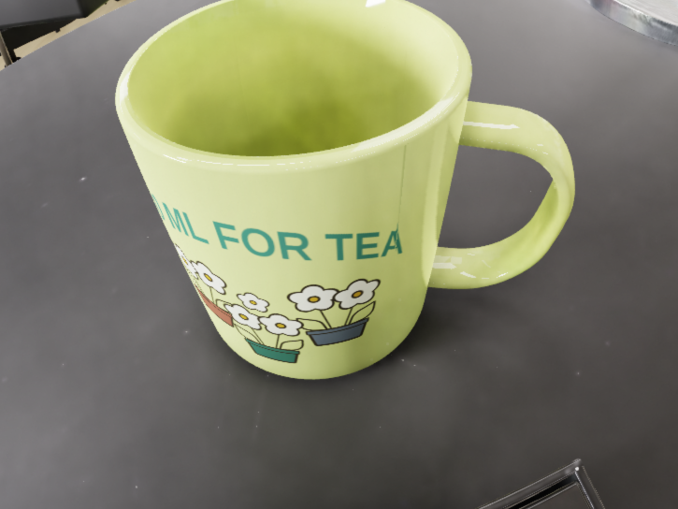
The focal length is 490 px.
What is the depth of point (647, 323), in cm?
16.7
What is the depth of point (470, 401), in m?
0.150
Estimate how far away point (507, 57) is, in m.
0.293
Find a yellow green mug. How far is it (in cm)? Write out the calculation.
Location: (321, 275)
Opposite edges: (177, 251), (472, 70)
Span in pixels = √((472 - 177)² + (251 - 70)²) = 346 px
Real span ≈ 8.1 cm
Depth = focal length × real span / span in pixels = 490 × 8.1 / 346 = 11.5 cm
